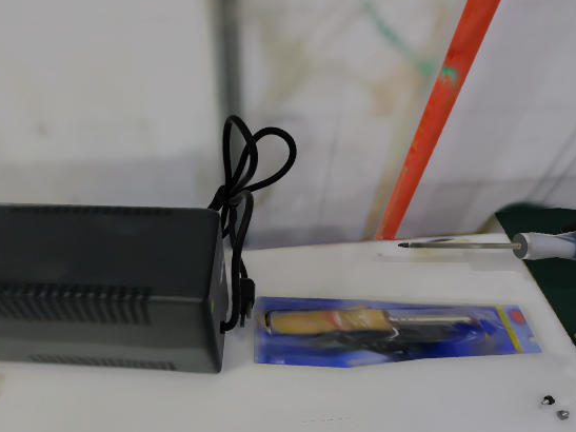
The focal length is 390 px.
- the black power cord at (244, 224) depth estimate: 0.325 m
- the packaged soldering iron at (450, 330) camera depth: 0.407 m
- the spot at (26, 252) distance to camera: 0.286 m
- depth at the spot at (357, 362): 0.394 m
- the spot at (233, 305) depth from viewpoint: 0.341 m
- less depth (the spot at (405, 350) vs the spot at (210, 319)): the spot at (210, 319)
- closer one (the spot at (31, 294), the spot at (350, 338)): the spot at (31, 294)
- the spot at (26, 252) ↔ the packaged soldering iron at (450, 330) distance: 0.395 m
